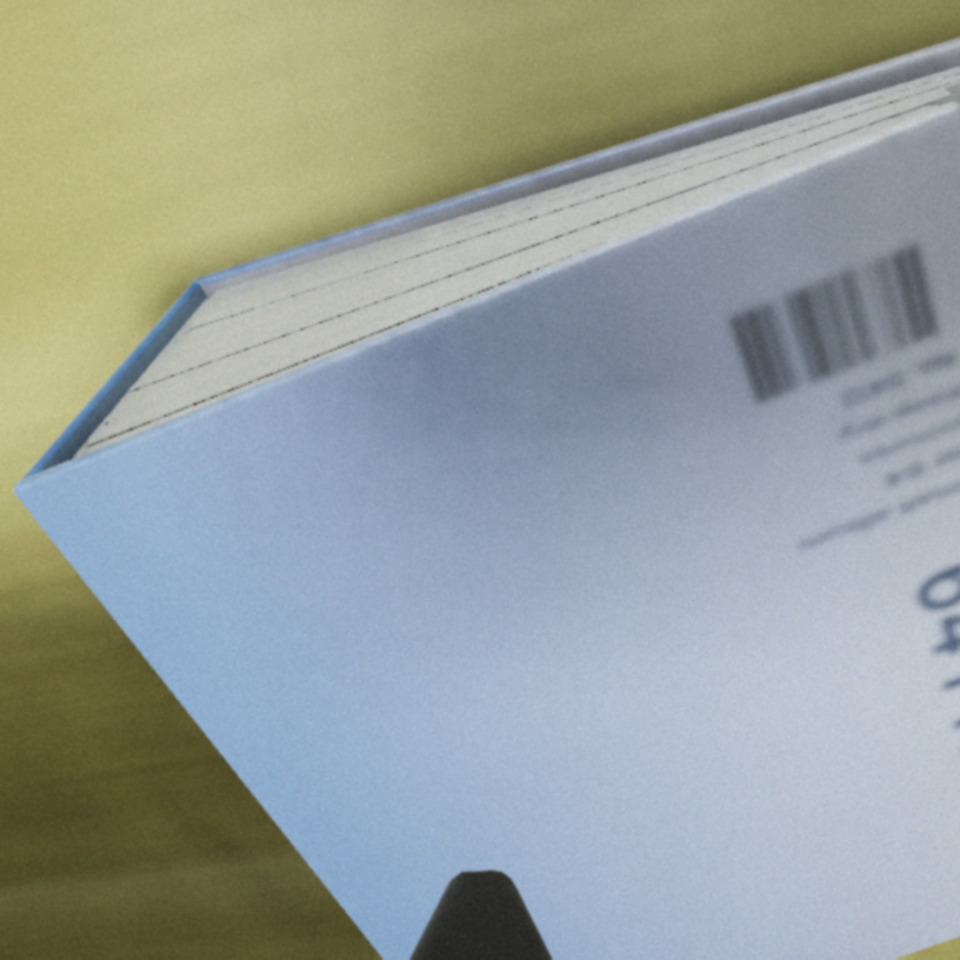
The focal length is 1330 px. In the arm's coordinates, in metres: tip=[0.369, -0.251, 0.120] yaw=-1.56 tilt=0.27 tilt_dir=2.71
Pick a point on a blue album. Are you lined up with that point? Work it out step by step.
Blue album: at (789, 394)
Spot straight below the gripper: (549, 426)
Error right in the image ≈ 0.029 m
Error up in the image ≈ 0.003 m
Image right, in the arm's axes = (cos(yaw), sin(yaw)) = (cos(-1.56), sin(-1.56)) = (0.011, -1.000)
Image up, in the arm's axes = (-sin(yaw), cos(yaw)) = (1.000, 0.011)
Move = error right * image right + error up * image up = 0.029 * (0.011, -1.000) + 0.003 * (1.000, 0.011) = (0.003, -0.029) m
New position = tip + move = (0.369, -0.251) + (0.003, -0.029) = (0.372, -0.280) m
Length of the move = sqrt(0.003^2 + (-0.029)^2) = 0.029 m
Lined up (within 0.02 m)? 0.029 >= 0.02, so no
